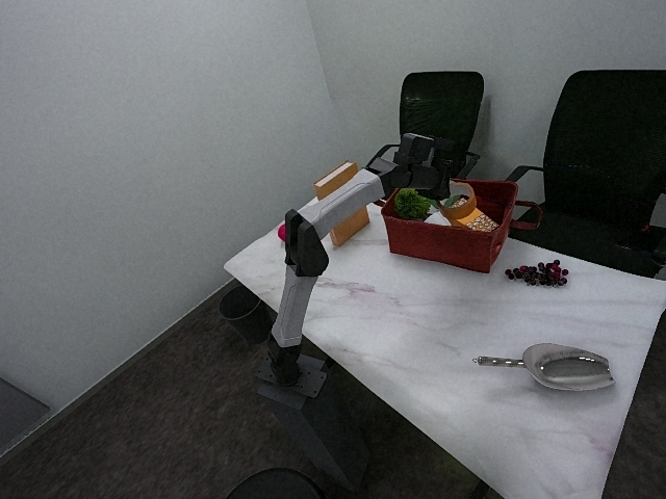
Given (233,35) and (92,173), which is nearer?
(92,173)

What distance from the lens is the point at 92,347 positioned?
1.898 meters

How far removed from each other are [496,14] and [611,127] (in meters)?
0.620

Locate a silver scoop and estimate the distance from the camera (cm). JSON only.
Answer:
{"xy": [551, 361], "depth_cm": 79.7}

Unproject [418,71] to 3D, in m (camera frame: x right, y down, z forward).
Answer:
(0.436, -0.906, 1.797)

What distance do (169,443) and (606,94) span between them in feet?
7.519

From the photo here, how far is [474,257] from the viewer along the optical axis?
1022 millimetres

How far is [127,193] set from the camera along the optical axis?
1.758m

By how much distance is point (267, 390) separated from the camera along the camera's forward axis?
0.936 meters

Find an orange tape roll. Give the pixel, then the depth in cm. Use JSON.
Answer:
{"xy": [465, 188], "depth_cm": 92.1}

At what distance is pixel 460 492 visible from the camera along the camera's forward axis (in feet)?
4.089

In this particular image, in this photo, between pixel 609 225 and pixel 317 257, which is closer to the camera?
pixel 317 257

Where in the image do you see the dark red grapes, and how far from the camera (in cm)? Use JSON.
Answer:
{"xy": [557, 271], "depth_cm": 95.9}

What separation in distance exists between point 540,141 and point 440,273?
95.2 centimetres

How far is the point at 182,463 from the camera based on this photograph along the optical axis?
5.148 feet

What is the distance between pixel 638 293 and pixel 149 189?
199.0 cm

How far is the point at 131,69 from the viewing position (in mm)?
1595

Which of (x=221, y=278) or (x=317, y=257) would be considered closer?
(x=317, y=257)

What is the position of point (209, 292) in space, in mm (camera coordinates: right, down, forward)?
(-795, 278, 2281)

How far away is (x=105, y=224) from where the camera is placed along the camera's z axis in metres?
1.738

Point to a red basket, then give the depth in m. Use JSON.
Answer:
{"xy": [487, 245], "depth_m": 0.972}
